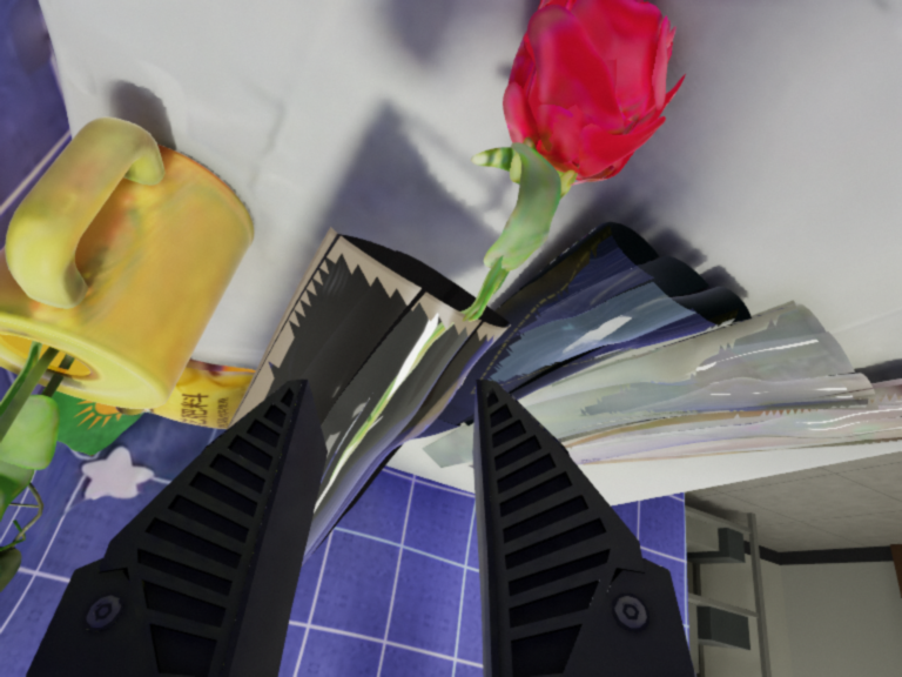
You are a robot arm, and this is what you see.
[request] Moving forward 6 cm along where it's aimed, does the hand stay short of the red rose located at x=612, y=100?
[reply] yep
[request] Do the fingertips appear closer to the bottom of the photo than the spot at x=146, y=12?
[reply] yep
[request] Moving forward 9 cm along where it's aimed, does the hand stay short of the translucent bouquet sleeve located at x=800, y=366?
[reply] yep
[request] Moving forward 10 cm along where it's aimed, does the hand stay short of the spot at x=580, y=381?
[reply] yep
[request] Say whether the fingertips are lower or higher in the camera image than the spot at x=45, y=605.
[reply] higher
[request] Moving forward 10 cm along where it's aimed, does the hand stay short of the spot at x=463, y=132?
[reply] yep
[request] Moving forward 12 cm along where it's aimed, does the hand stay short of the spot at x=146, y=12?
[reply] yep
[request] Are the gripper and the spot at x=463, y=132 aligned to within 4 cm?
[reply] yep
